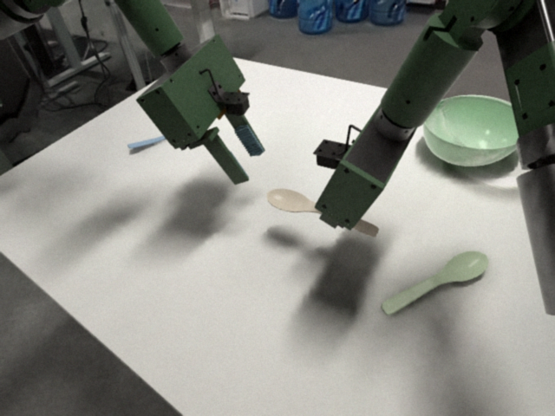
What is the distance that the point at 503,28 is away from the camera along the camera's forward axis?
26.9 cm

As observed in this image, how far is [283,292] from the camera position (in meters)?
0.50

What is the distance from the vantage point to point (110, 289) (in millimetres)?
533

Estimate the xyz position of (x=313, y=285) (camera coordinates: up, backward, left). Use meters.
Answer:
(-0.101, -0.507, -0.047)

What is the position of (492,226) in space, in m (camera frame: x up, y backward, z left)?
(-0.026, -0.547, -0.300)

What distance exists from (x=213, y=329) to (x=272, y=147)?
0.37 meters

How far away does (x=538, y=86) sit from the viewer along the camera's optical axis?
0.25m

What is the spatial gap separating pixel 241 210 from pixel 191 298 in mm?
167

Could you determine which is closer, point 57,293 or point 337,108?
point 57,293

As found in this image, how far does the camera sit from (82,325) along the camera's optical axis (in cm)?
49.8

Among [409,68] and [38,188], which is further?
[38,188]

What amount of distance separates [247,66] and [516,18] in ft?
2.58

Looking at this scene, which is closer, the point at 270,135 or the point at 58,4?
the point at 58,4

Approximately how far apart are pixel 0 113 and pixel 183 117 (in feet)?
4.69

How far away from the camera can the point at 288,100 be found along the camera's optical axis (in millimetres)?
839

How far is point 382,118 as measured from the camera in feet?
1.15

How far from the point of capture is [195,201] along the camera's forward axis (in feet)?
2.10

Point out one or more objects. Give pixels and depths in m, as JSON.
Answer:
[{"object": "green spoon", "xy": [473, 263], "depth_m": 0.501}, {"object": "beige spoon", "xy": [279, 197], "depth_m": 0.533}]
